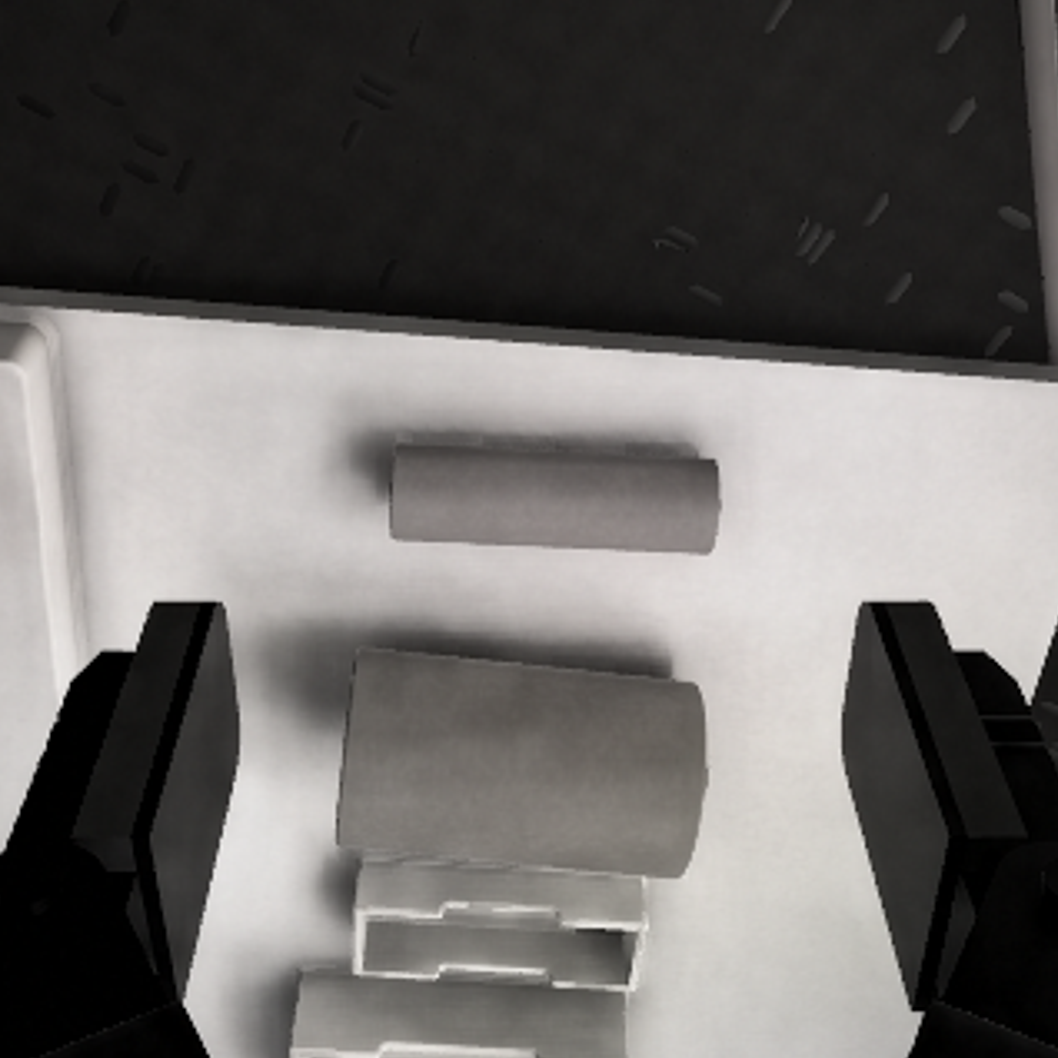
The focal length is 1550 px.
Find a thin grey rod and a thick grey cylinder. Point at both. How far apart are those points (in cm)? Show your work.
Thin grey rod: pixel (640, 497), depth ≈ 23.4 cm
Thick grey cylinder: pixel (444, 740), depth ≈ 24.3 cm
Gap in the image plane ≈ 4.8 cm
Depth gap = 24.3 − 23.4 = 0.9 cm
Distance = √(gap in the image plane² + depth gap²) = √(4.8² + 0.9²) = 4.9 cm
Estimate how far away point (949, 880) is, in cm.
13.2
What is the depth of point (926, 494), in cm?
25.0
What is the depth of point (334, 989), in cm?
30.9
